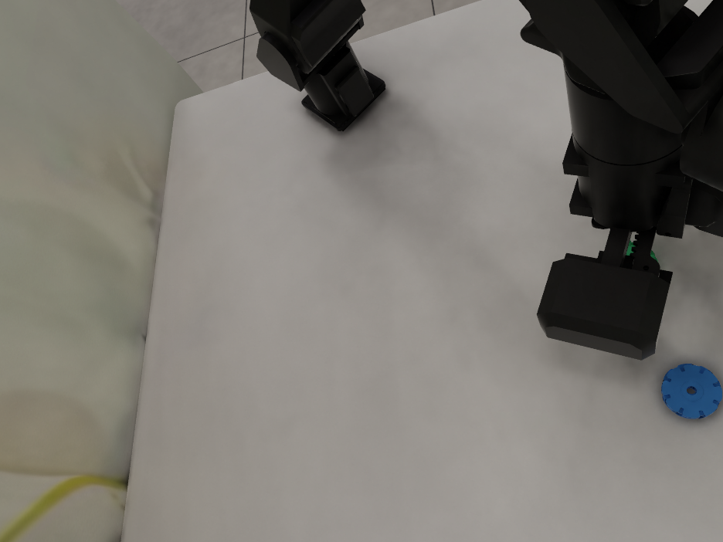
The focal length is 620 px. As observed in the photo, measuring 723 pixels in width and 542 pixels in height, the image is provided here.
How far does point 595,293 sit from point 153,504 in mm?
375

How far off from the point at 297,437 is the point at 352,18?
1.084 ft

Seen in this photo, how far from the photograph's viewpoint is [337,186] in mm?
564

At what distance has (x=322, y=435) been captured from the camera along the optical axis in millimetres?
463

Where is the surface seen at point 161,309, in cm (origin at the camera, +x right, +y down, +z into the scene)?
(-18.5, 3.6, 57.8)

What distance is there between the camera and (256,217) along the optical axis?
0.585m

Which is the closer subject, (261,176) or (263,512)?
(263,512)

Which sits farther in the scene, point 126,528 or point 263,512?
point 126,528

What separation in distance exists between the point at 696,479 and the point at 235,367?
0.344 meters

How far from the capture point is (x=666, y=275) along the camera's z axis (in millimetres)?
345

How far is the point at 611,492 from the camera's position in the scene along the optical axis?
1.231 feet

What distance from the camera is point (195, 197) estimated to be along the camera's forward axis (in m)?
0.628

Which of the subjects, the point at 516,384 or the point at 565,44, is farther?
the point at 516,384

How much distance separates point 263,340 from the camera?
0.521 m

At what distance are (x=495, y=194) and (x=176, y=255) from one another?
309 mm

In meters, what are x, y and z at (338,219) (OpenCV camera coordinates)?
(-0.020, -0.045, 0.547)

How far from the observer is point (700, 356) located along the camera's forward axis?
38.9 cm
